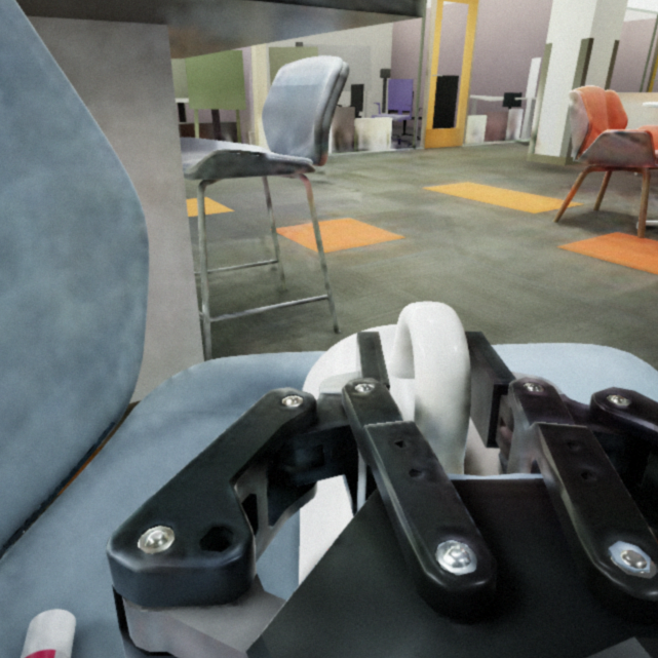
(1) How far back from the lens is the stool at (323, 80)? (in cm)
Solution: 150.7
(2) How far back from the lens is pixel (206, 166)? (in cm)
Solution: 135.9
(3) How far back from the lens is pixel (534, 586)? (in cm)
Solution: 7.6
